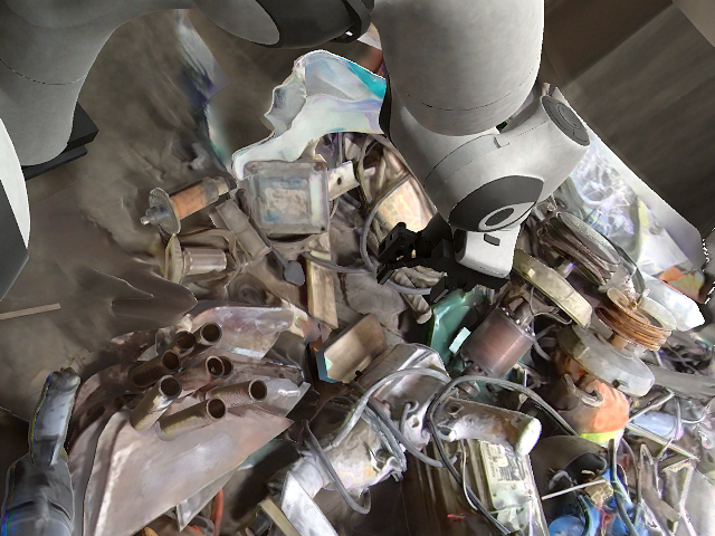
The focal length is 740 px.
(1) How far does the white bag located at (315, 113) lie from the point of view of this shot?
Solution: roughly 95.7 cm
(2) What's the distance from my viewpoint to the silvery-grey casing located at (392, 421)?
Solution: roughly 87.8 cm
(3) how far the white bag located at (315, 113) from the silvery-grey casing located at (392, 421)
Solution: roughly 40.5 cm
